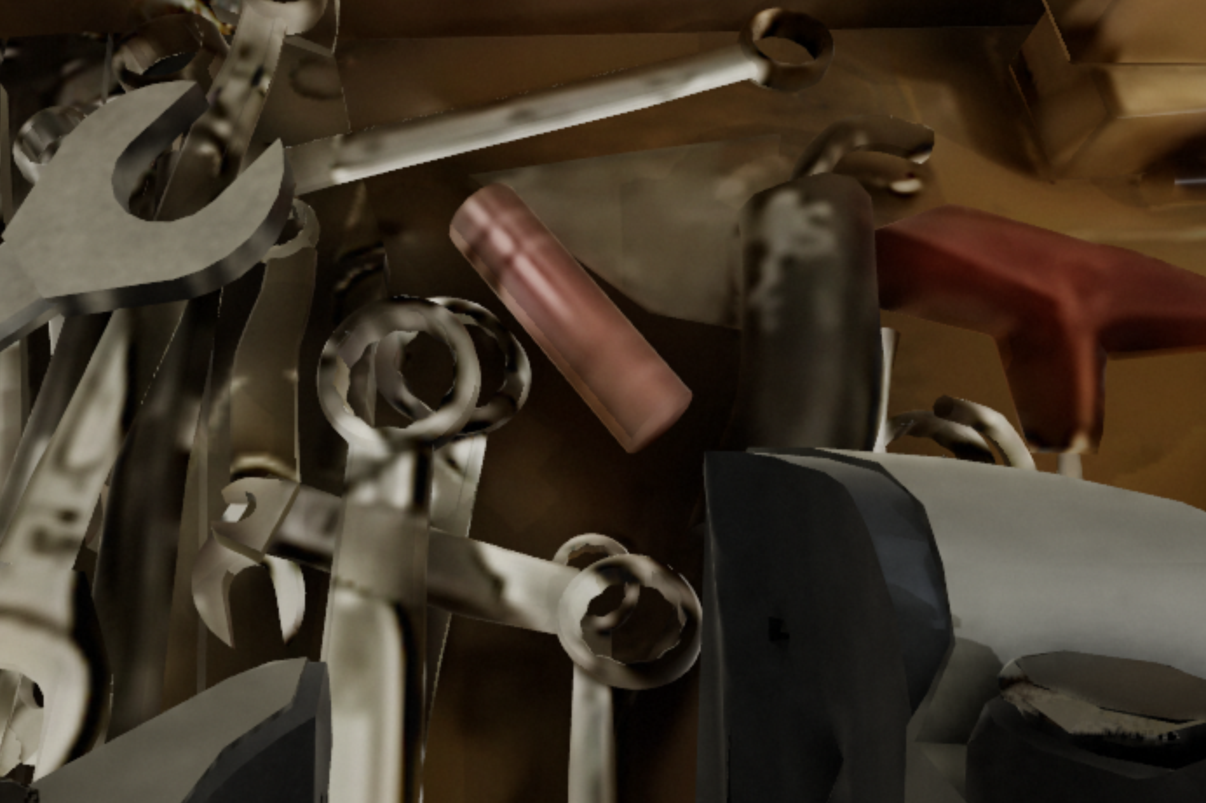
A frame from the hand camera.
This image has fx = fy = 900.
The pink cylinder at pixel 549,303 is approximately 1.8 cm in width.
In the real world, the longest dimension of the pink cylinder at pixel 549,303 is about 6.8 cm.
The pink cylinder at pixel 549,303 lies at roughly 18.9 cm from the camera.
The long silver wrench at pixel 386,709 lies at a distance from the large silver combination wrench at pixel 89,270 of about 9.7 cm.
